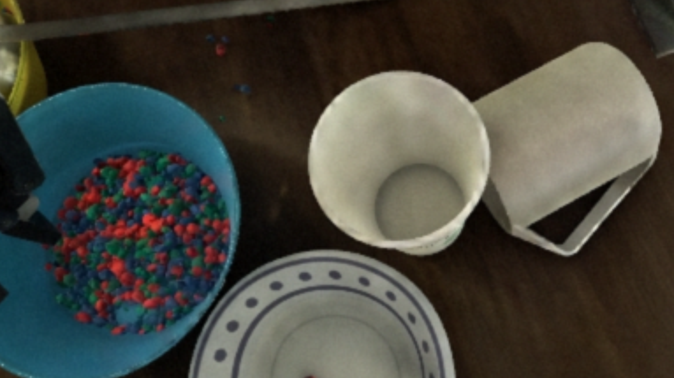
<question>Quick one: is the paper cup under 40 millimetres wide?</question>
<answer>Nope</answer>
